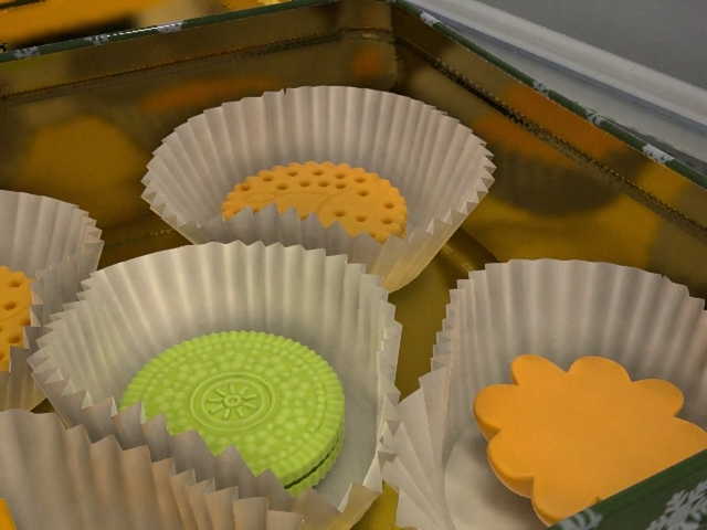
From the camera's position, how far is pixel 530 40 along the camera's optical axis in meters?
0.363

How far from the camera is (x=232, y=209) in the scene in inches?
9.44

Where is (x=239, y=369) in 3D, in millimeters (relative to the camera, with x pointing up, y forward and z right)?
(-22, 193, -24)

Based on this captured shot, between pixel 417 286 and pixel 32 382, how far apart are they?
9.5 cm

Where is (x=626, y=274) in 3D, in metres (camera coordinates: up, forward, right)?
(-0.002, 0.197, 0.057)

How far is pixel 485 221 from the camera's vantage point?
0.805 feet

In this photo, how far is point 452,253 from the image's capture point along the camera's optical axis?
0.808 ft

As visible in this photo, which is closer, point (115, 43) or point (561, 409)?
point (561, 409)

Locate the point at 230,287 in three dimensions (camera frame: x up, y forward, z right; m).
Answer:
(-0.005, 0.205, -0.027)

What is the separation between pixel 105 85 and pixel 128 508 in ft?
0.385

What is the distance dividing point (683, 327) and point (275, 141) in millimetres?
126

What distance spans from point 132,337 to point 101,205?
0.062m

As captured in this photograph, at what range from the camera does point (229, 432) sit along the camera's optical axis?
17.8 centimetres

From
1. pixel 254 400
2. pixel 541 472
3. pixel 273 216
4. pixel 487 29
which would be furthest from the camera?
pixel 487 29

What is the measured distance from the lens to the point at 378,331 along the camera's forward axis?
181 millimetres

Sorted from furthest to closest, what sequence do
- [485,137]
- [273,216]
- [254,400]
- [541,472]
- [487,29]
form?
1. [487,29]
2. [485,137]
3. [273,216]
4. [254,400]
5. [541,472]

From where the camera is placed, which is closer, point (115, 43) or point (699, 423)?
point (699, 423)

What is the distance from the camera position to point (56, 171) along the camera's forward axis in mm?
238

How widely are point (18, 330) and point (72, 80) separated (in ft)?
0.214

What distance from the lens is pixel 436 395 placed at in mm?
163

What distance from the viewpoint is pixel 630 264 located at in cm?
20.0

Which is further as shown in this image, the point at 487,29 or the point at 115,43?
the point at 487,29

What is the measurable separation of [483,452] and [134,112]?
12.4 centimetres
